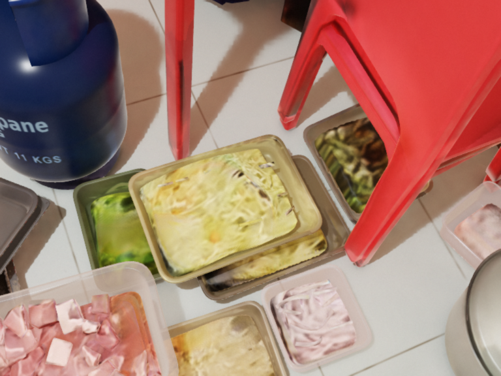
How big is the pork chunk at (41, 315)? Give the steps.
Actual span ≈ 4.8 cm
Edges: (29, 319), (56, 312)
Apparent span = sqrt((56 - 29)^2 + (319 - 312)^2) = 28 px
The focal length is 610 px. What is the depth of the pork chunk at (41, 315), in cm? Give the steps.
Distance = focal length * actual span / apparent span = 610 * 4.8 / 28 = 104.6 cm
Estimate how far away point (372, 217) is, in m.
1.17
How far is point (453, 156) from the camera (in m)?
1.05
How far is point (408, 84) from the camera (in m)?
0.94
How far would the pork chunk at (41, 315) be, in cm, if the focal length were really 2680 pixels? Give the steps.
Distance = focal length * actual span / apparent span = 2680 * 4.8 / 28 = 459.4 cm
